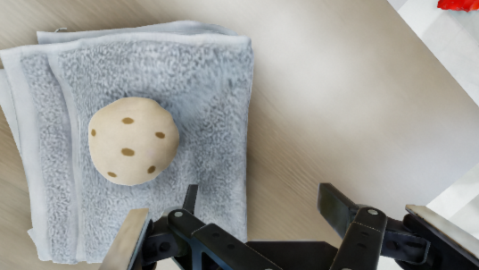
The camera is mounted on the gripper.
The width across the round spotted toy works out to 5cm.
